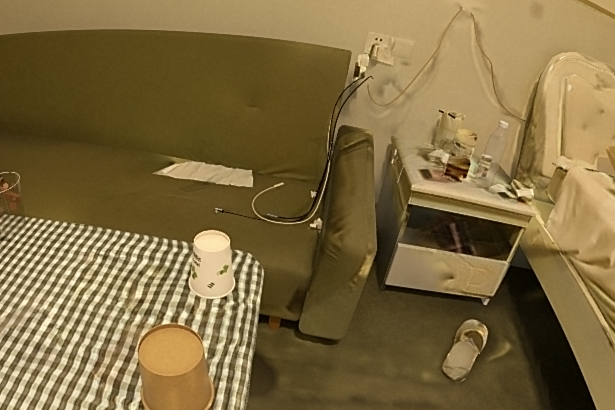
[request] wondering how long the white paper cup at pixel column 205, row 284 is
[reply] 103mm.
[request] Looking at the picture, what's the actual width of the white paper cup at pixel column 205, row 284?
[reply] 58mm.
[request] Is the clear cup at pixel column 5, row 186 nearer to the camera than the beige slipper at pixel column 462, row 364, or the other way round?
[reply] The clear cup.
